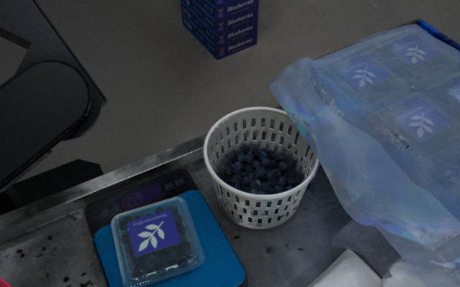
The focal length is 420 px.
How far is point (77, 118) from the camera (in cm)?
47.0
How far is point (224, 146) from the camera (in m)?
0.717
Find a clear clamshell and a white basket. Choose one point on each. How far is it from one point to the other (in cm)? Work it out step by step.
Clear clamshell: at (160, 227), depth ≈ 60.5 cm
White basket: at (279, 114), depth ≈ 69.2 cm
Offset in the image plane ≈ 24.9 cm
Depth offset = 69.2 - 60.5 = 8.7 cm
Distance = √(offset in the image plane² + depth offset²) = √(24.9² + 8.7²) = 26.4 cm
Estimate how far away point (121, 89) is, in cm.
216.0
